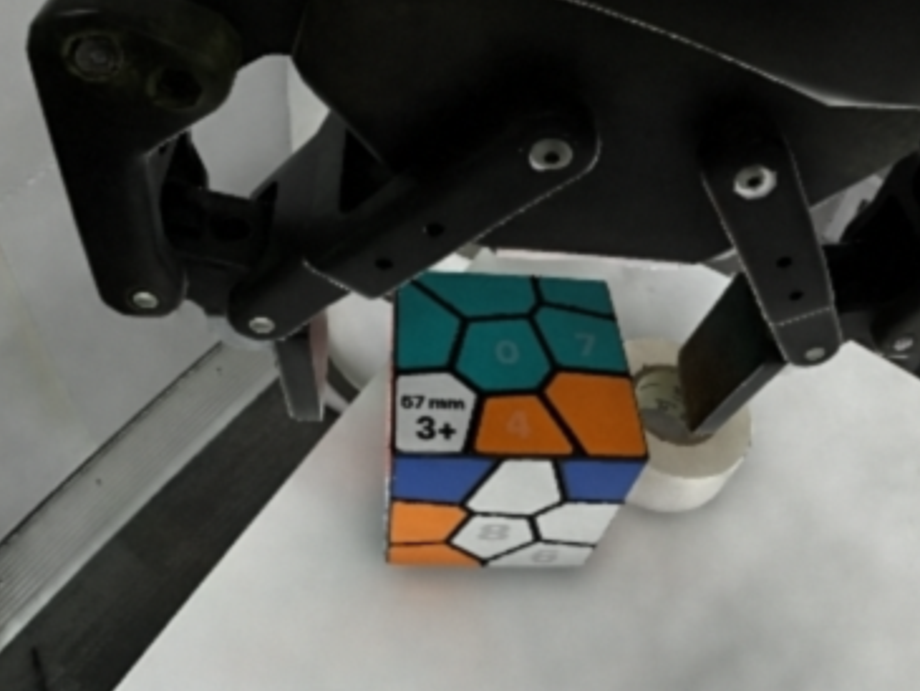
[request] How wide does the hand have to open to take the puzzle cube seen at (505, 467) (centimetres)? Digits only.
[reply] 5.7
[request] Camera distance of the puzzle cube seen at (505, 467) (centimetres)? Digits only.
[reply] 14.7
